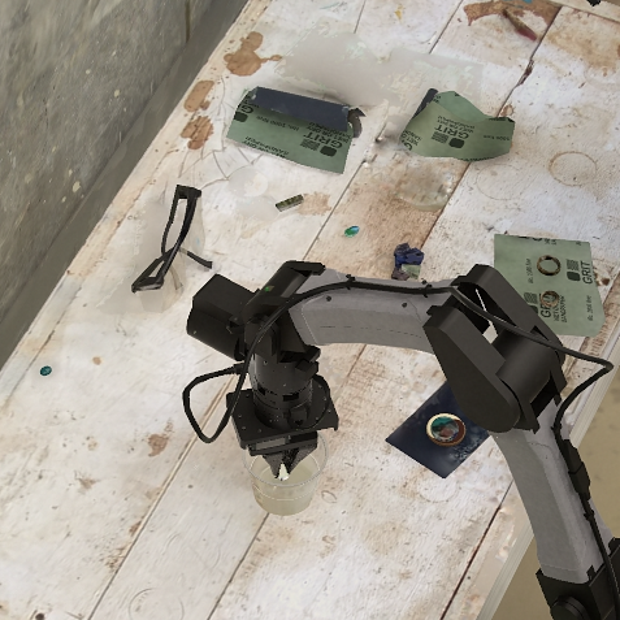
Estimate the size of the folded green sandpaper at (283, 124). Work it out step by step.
Real size ≈ 13.9 cm
Opposite edges: (235, 113), (350, 141)
Size in pixels = √((350 − 235)² + (141 − 113)²) = 118 px
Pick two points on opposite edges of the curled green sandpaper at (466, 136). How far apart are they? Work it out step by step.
Real size ≈ 11.7 cm
Opposite edges: (413, 116), (508, 153)
Size in pixels = √((508 − 413)² + (153 − 116)²) = 102 px
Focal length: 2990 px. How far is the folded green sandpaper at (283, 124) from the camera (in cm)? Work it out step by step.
Distance = focal length × real size / size in pixels = 2990 × 13.9 / 118 = 352.2 cm
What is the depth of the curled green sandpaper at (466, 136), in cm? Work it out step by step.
Distance = focal length × real size / size in pixels = 2990 × 11.7 / 102 = 343.0 cm
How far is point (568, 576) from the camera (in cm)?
281.5
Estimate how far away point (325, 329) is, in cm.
280.6
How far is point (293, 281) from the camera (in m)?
2.849
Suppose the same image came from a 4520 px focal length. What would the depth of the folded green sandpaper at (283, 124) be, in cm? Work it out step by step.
Distance = focal length × real size / size in pixels = 4520 × 13.9 / 118 = 532.4 cm
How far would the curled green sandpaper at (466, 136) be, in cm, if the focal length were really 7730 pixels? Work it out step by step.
Distance = focal length × real size / size in pixels = 7730 × 11.7 / 102 = 886.7 cm
